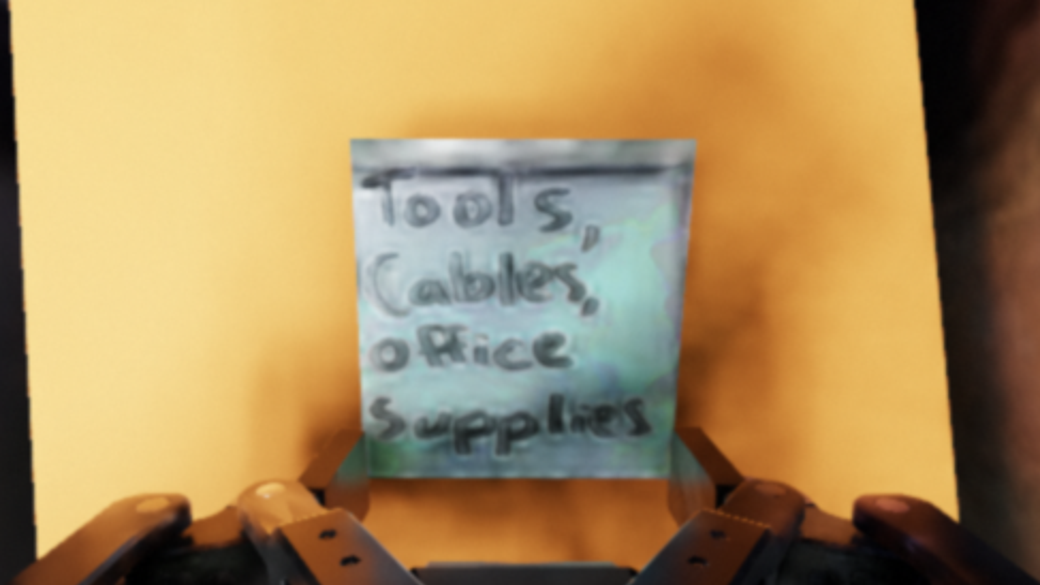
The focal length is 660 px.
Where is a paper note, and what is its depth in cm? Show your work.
Pixel: (581, 338)
Endpoints: (523, 139), (523, 478)
Apparent size = 478 - 139 = 339 px
True size ≈ 8.2 cm
Depth = focal length · true size / apparent size = 660 · 8.2 / 339 = 16.0 cm
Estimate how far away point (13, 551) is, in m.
0.223
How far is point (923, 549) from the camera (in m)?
0.099
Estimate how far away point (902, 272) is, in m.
0.194
